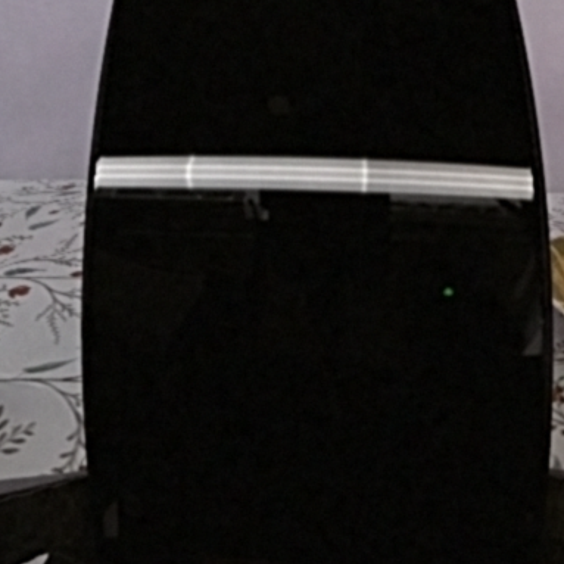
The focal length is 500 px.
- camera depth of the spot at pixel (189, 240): 7.2 cm
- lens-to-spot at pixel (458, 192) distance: 6.8 cm
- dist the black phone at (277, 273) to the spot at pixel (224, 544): 4.2 cm
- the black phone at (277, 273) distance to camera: 7.0 cm
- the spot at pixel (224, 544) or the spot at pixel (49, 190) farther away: The spot at pixel (49, 190)
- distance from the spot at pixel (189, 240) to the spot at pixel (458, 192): 4.0 cm
